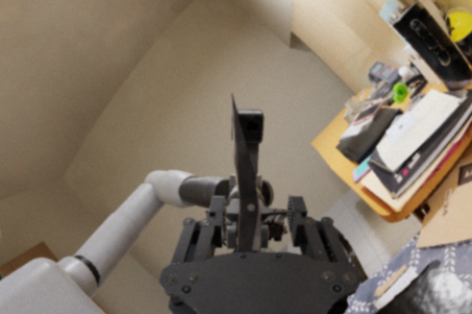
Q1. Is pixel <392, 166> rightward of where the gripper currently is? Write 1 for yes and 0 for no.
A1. 1

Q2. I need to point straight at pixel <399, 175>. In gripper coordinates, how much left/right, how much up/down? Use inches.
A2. right by 11.8, then down by 5.9

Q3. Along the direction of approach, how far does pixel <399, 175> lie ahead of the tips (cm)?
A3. 26.9

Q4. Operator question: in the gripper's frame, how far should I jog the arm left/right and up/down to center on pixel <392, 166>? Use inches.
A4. right by 11.3, then down by 5.5

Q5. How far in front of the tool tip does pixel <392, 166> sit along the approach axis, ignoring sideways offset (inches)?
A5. 11.2

